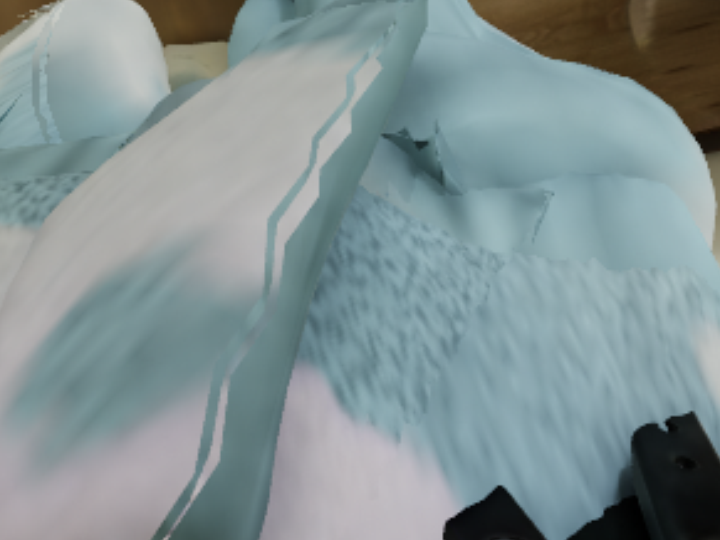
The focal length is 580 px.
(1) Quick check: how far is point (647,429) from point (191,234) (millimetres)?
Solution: Approx. 77 mm
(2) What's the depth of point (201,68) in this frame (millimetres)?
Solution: Approx. 802 mm
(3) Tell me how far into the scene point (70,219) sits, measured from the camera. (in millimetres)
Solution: Approx. 83 mm
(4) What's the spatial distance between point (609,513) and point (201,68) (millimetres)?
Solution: Approx. 828 mm
